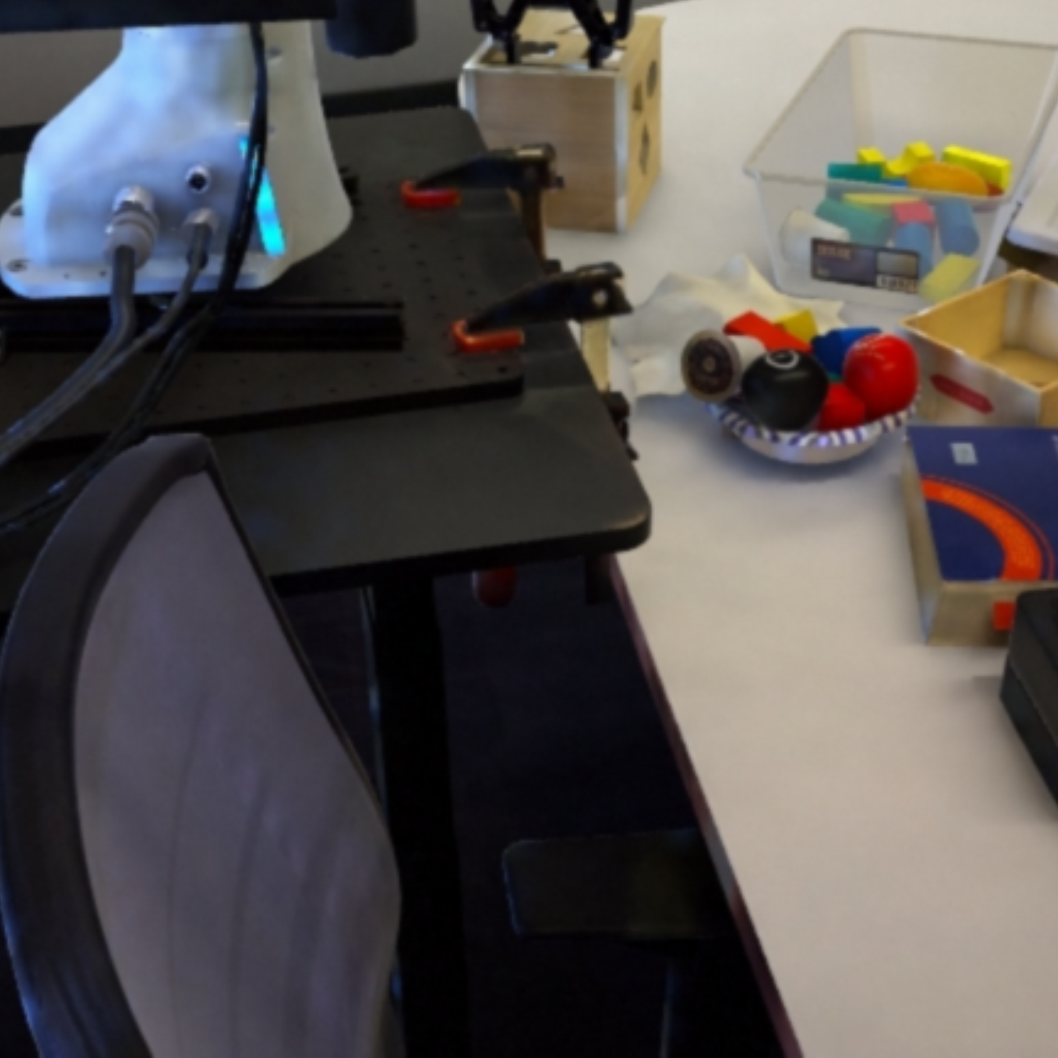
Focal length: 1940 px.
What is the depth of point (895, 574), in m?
1.220
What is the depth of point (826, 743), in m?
1.088
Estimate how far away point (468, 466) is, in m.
1.080
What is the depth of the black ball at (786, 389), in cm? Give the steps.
Physical size ≈ 5.7 cm
Edges: (754, 357), (815, 418)
Size in pixels = √((815 − 754)² + (418 − 357)²) = 86 px
Distance from the camera = focal length × physical size / size in pixels = 1940 × 5.7 / 86 = 128.6 cm
